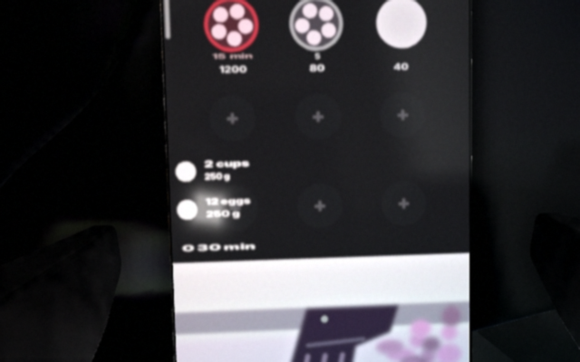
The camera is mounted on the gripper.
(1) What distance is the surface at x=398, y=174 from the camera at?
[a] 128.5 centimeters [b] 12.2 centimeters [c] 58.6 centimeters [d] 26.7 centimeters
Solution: b
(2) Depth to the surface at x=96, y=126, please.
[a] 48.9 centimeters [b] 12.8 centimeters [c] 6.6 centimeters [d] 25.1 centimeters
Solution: b
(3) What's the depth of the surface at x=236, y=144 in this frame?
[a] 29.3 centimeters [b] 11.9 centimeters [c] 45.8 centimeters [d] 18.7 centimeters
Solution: b
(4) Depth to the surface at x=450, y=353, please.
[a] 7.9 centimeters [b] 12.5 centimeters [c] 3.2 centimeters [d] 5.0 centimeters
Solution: b
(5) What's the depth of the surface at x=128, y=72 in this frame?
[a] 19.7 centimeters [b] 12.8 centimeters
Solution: b
